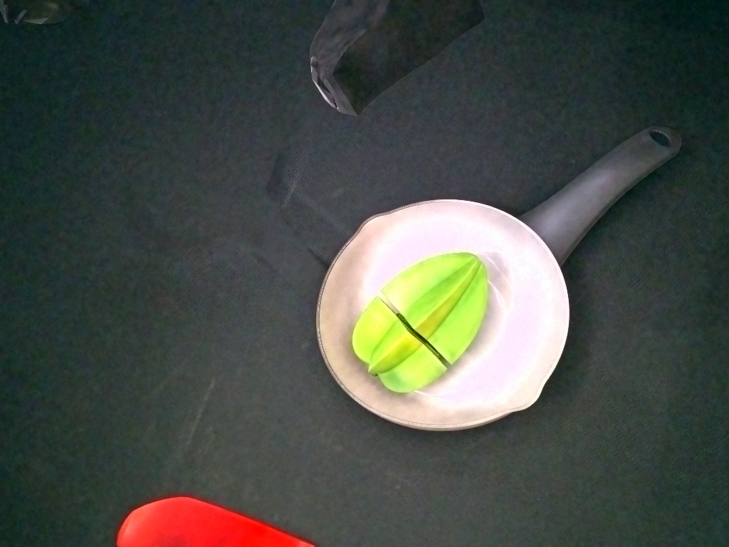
Question: Is the spot at (691, 213) at less than 0.5 m from the camera?
Answer: yep

Question: Is the green toy star fruit located at (416, 366) at less than 0.22 m from the camera?
Answer: nope

Question: Is the spot at (600, 58) at less than 0.3 m from the camera?
Answer: nope

Question: Is the spot at (475, 493) at less than 0.6 m from the camera?
Answer: yep

Question: Is the spot at (496, 112) at less than 0.54 m from the camera?
Answer: yep

